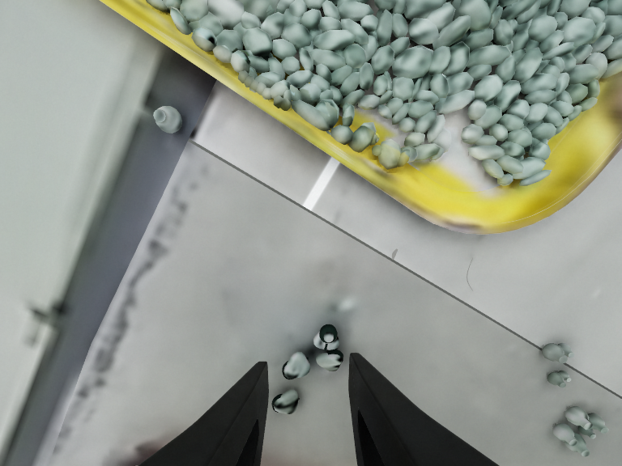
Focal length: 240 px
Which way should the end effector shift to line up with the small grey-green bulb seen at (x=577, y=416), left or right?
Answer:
right
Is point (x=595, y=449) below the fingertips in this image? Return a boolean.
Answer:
true
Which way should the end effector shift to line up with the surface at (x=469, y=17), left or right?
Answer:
right
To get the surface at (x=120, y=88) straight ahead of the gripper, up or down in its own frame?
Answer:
up
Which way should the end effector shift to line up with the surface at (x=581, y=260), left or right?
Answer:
right
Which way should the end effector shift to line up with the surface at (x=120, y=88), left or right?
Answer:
left
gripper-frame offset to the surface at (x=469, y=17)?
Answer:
right: 47 mm, up: 107 mm and forward: 16 mm
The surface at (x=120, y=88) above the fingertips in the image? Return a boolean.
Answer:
true
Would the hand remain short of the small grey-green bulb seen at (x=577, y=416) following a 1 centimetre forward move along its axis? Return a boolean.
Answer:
true
